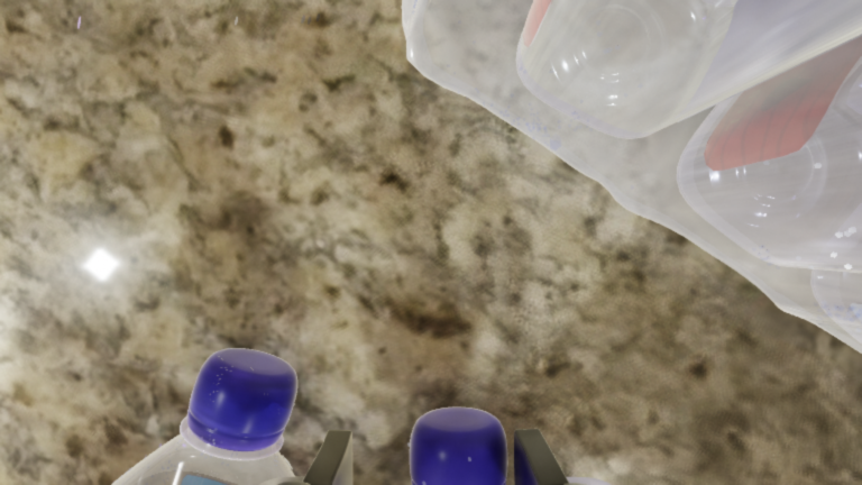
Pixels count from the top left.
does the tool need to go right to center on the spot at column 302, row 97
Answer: No
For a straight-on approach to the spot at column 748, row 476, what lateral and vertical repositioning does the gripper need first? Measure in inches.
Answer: 5 inches to the right / 1 inch down
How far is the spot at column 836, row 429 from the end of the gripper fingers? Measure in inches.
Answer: 6 inches
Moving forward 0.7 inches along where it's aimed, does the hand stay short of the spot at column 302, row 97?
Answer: Yes
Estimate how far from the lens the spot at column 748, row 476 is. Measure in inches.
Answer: 7 inches
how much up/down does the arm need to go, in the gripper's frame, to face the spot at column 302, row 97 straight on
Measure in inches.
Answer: 5 inches up
